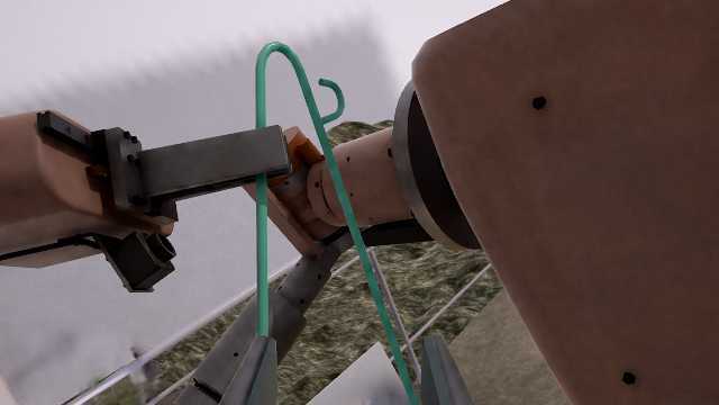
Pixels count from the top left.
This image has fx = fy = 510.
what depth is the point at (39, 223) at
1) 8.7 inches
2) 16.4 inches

1

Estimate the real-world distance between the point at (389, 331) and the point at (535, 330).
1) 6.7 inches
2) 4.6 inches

2

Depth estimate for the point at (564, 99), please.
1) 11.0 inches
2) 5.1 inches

1

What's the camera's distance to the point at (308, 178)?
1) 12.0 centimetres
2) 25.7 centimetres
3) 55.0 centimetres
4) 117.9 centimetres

3

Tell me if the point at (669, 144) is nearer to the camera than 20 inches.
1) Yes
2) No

1

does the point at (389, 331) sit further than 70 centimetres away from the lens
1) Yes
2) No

2

